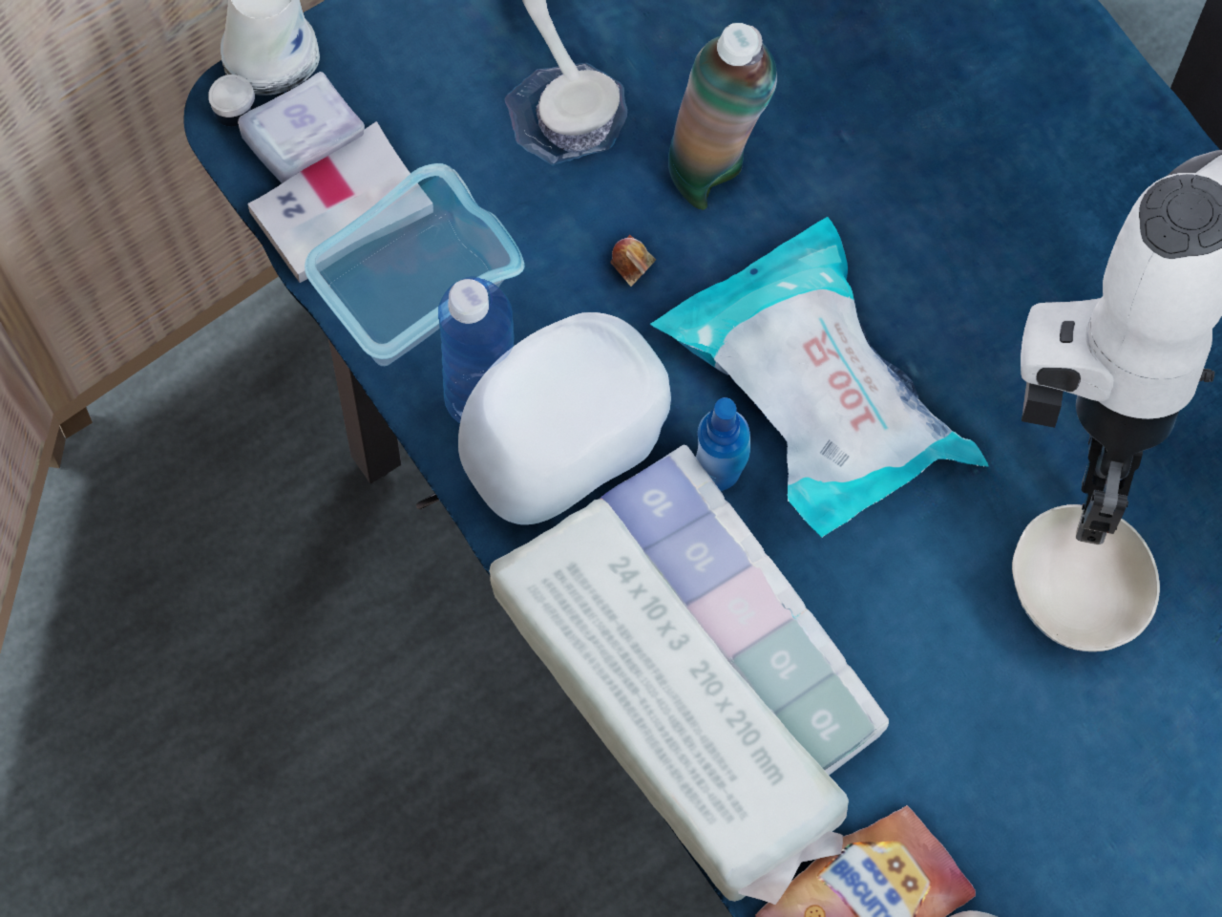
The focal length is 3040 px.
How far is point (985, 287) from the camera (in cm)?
249.3
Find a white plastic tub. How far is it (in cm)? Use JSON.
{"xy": [534, 464], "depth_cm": 230.2}
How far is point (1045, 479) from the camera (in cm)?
243.6
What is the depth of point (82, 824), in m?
3.101
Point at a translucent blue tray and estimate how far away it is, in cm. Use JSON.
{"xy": [395, 246], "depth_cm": 243.5}
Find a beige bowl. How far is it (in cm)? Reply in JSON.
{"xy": [1106, 589], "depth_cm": 239.7}
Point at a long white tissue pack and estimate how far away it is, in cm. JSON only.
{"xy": [578, 576], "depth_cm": 232.6}
